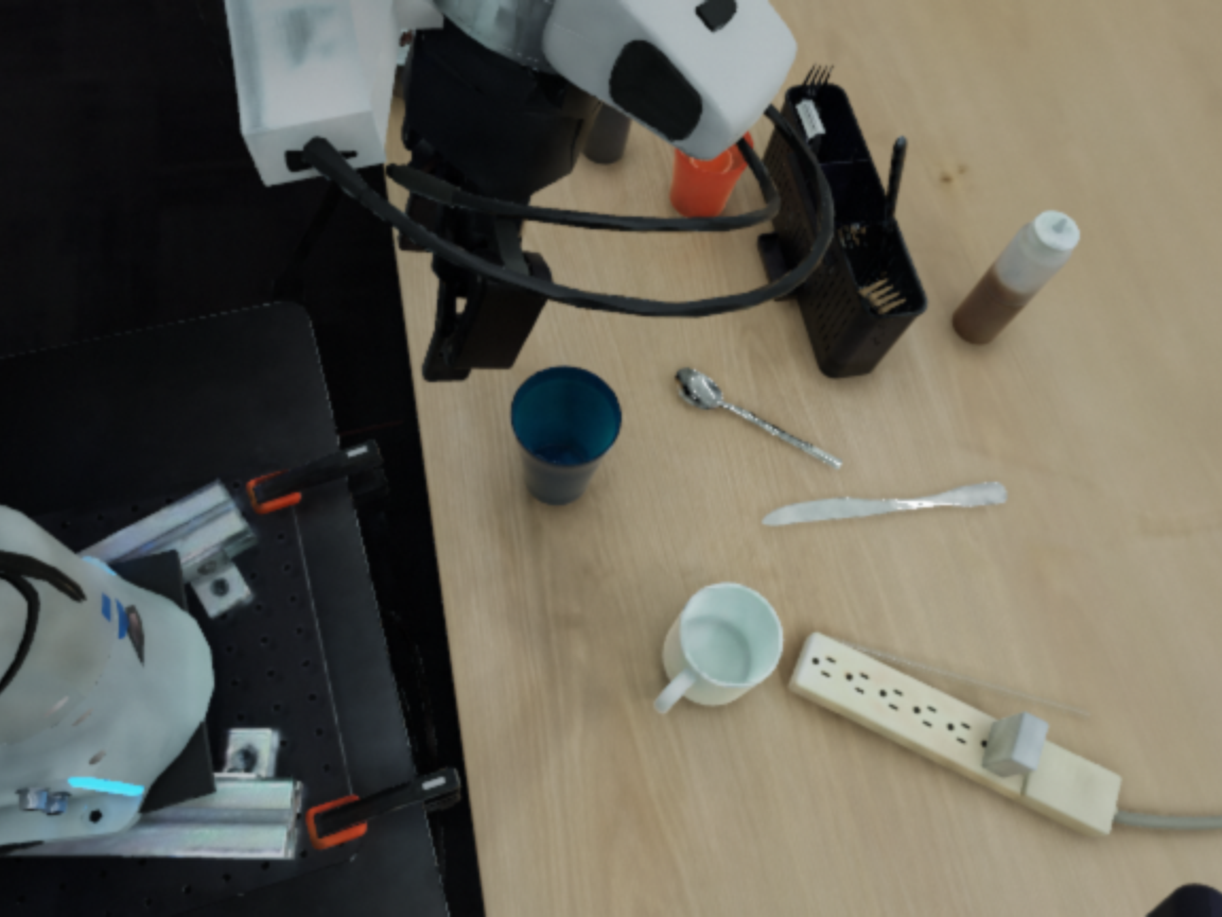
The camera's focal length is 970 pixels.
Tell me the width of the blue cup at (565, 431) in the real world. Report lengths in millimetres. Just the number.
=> 86
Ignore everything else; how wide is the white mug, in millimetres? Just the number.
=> 92
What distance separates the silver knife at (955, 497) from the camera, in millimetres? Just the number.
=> 871
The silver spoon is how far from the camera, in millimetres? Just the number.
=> 896
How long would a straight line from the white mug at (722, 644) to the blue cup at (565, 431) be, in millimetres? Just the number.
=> 223
